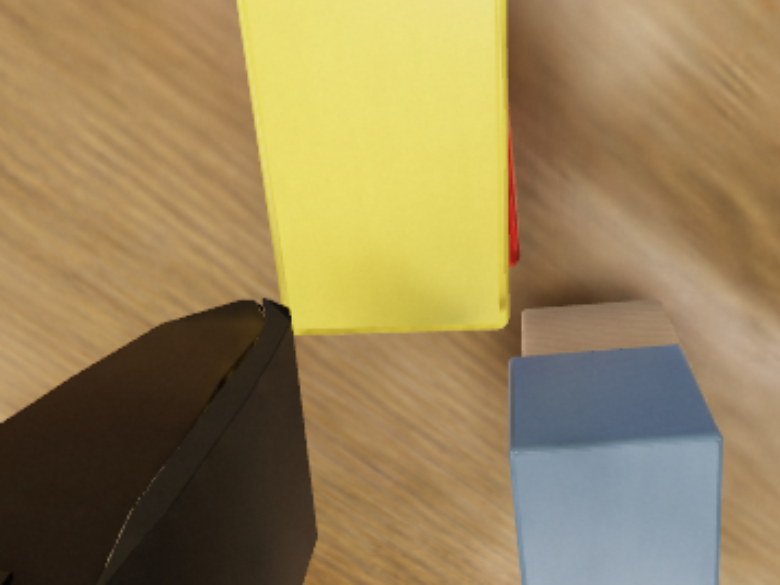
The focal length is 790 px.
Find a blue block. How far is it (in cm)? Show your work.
Position in the image: (597, 548)
Endpoints: (517, 533), (720, 533)
Size in the image = 720 - 517 = 203 px
Real size: about 3.0 cm
Distance from the camera = focal length * real size / size in the image = 790 * 3.0 / 203 = 11.7 cm
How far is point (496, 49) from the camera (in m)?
0.088
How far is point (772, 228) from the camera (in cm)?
15.9
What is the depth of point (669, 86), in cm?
14.7
